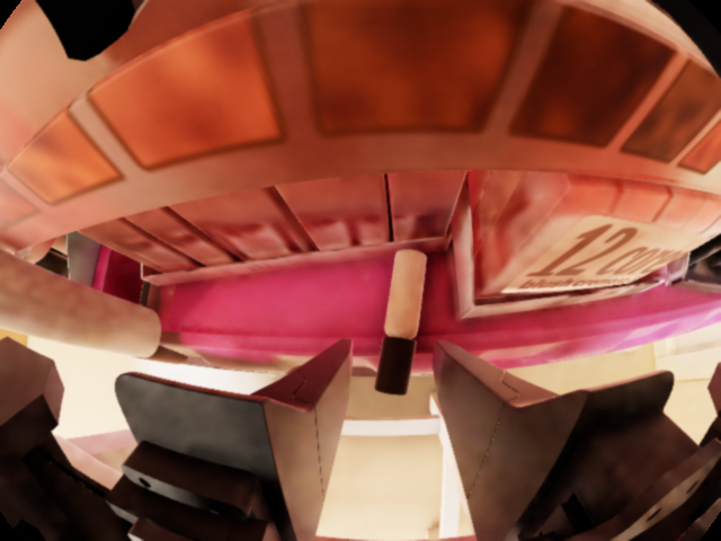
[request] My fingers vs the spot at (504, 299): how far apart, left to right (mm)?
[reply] Around 55 millimetres right.
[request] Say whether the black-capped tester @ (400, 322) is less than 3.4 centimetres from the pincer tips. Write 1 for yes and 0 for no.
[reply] 1
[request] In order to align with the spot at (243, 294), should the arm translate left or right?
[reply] That's left.
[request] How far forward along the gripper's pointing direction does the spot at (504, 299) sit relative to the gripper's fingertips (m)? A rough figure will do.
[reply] 0.03 metres more.
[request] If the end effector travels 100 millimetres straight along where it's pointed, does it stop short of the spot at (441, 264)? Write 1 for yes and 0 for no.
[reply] 0
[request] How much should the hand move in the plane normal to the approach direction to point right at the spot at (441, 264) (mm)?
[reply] Go 26 millimetres right and 25 millimetres up.
